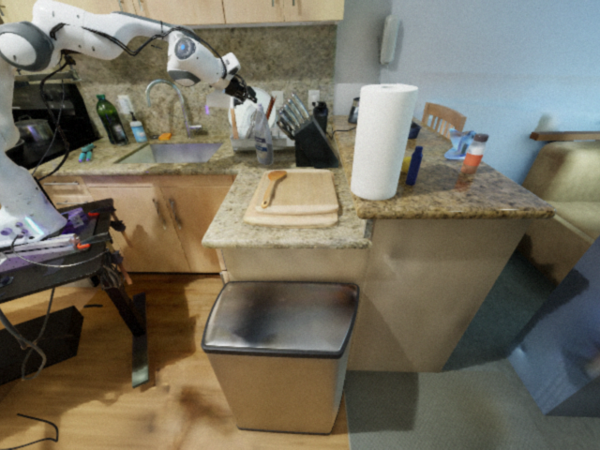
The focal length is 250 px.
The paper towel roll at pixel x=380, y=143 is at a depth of 0.6 metres.
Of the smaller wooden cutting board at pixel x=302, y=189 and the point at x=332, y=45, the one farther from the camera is the point at x=332, y=45.
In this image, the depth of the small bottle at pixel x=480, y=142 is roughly 0.8 metres.
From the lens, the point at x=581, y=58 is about 1.5 metres away.
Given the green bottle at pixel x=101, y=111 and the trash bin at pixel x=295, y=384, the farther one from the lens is the green bottle.
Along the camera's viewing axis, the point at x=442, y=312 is 1.0 metres out.
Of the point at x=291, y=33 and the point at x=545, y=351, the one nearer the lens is the point at x=545, y=351.
